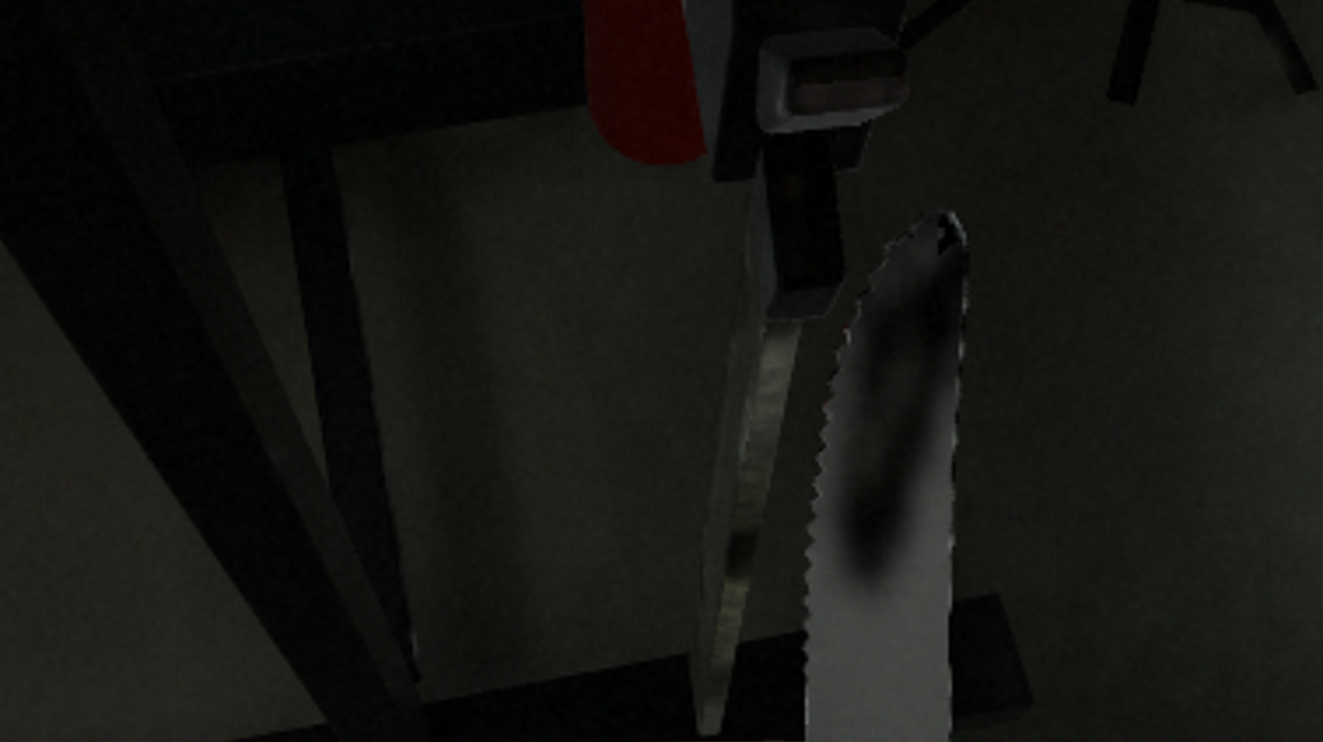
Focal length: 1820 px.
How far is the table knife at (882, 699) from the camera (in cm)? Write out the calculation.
Real size ≈ 1.6 cm
Edge pixels: (805, 698), (951, 700)
Apparent size = sqrt((951 - 805)^2 + (700 - 698)^2) = 146 px
Depth = focal length * real size / apparent size = 1820 * 1.6 / 146 = 19.9 cm
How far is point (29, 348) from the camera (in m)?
1.139
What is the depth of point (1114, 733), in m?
1.069
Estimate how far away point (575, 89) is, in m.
1.034
